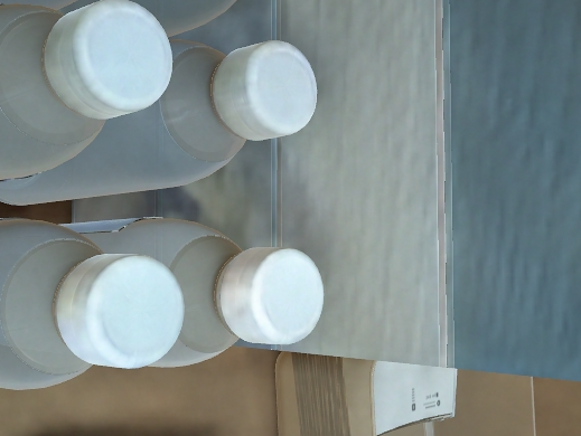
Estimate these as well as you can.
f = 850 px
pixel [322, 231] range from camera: 0.312 metres
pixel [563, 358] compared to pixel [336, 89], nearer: pixel [563, 358]
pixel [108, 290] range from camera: 0.229 metres
